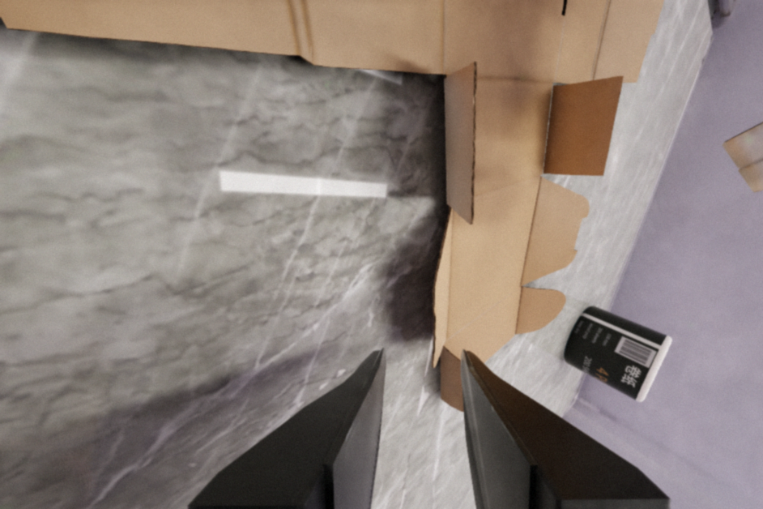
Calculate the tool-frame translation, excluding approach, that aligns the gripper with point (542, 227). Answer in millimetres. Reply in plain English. It's 101 mm to the right and 80 mm up.
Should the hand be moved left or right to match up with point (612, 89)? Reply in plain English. Right, judging by the image.
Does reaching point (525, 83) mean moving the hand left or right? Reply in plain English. Confirmed: right.
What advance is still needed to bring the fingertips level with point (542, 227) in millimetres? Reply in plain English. Looks like 105 mm.
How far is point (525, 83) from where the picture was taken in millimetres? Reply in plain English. 168 mm, roughly.
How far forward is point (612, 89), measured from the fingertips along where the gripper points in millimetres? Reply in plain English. 41 mm.
